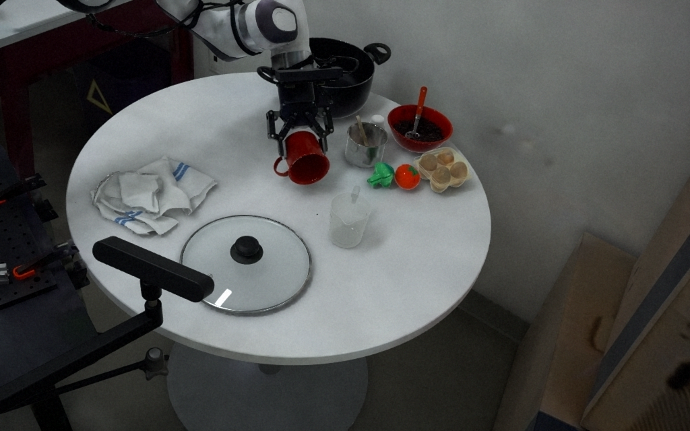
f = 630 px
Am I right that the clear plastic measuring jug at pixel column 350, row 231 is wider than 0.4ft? No
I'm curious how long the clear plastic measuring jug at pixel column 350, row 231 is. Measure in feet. 0.4ft
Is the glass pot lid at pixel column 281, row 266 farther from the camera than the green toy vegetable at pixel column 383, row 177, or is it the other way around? The green toy vegetable
